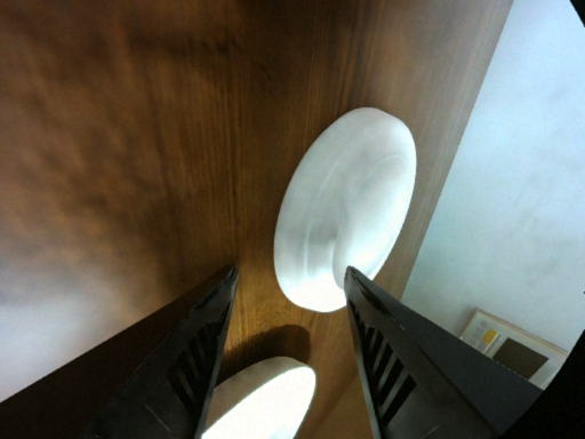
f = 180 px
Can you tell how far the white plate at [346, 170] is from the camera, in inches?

4.1 in

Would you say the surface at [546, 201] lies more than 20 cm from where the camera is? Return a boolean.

true

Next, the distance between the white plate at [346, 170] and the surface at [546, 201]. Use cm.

45.1 cm

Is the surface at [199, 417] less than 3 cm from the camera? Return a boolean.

false

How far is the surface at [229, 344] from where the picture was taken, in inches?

4.7 in

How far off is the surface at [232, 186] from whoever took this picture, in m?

0.086 m

